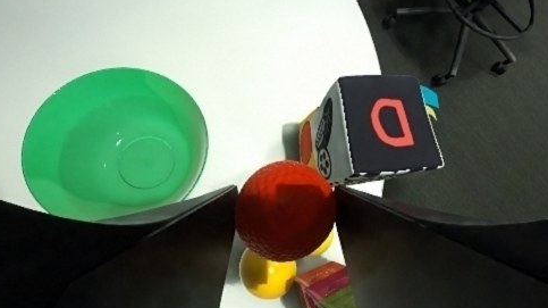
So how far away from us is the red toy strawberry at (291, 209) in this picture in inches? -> Depth: 3.6 in.
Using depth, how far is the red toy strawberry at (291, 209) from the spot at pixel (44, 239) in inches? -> The distance is about 2.8 in.
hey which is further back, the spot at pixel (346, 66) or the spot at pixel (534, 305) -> The farther one is the spot at pixel (346, 66).
